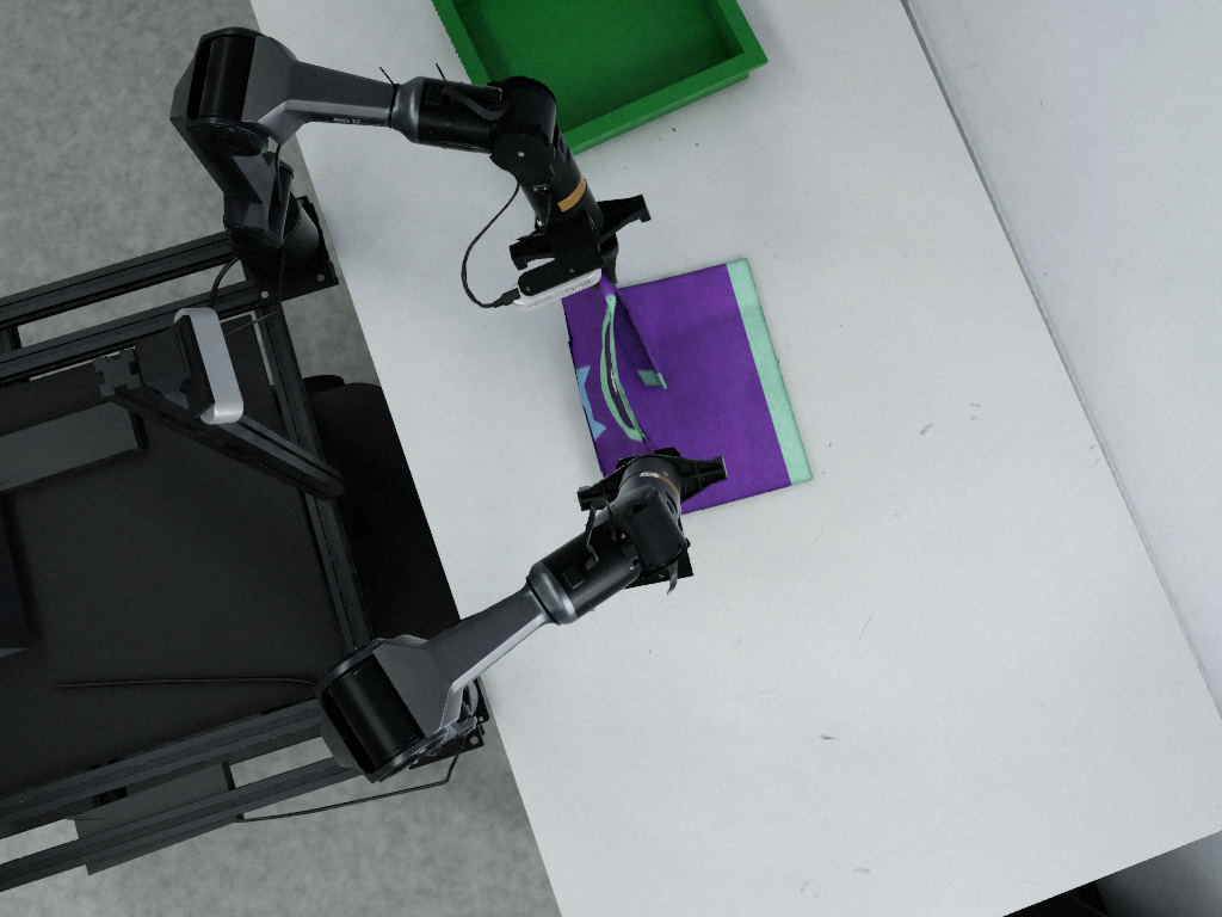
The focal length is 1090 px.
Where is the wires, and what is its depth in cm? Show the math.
Position in the image: (137, 683)
Edges: (68, 683), (312, 681)
Apparent size = √((312 - 68)² + (683 - 681)²) = 244 px
Actual size ≈ 29.9 cm
Depth = focal length · actual size / apparent size = 1090 · 29.9 / 244 = 133.6 cm
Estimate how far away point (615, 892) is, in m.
1.250
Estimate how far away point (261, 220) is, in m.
1.191
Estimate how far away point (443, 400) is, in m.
1.345
